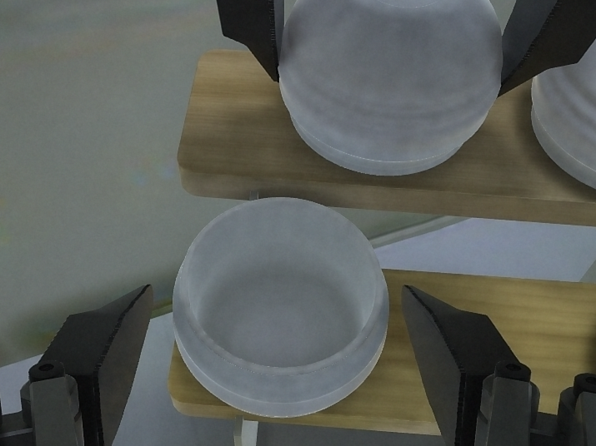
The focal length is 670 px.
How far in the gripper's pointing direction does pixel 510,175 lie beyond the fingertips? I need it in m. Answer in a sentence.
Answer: Looking down the gripper's axis, the fingertips are behind pixel 510,175 by 0.015 m.
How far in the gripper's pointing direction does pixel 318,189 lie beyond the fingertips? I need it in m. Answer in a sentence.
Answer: Looking down the gripper's axis, the fingertips are behind pixel 318,189 by 0.015 m.
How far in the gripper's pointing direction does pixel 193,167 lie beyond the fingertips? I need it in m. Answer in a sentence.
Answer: Looking down the gripper's axis, the fingertips are behind pixel 193,167 by 0.017 m.
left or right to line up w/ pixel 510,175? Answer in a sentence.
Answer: Relative to the gripper, pixel 510,175 is on the right.
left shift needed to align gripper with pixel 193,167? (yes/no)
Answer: yes
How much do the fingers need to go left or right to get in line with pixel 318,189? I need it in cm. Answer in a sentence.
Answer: The side-to-side move that centers the gripper on pixel 318,189 is 1.2 cm right.
